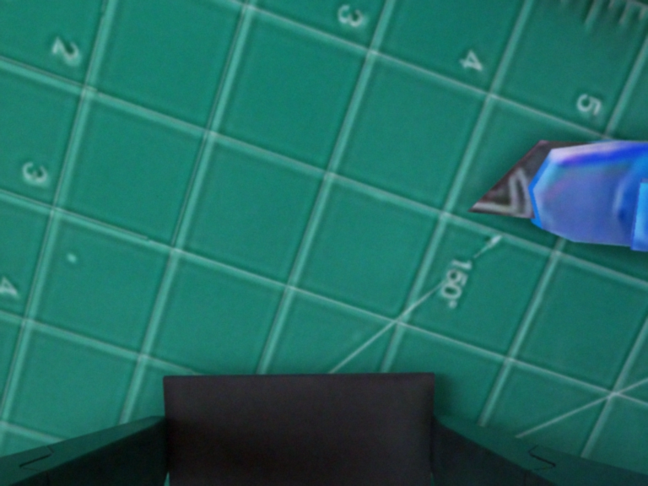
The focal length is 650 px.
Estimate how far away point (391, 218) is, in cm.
13.6
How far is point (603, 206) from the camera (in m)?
0.124
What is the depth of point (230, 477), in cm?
14.4
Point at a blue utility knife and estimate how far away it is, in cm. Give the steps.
Location: (593, 180)
Endpoints: (557, 235), (559, 140)
Apparent size = sqrt((559 - 557)^2 + (235 - 140)^2) = 95 px
Real size: about 1.8 cm
Depth = focal length * real size / apparent size = 650 * 1.8 / 95 = 12.3 cm
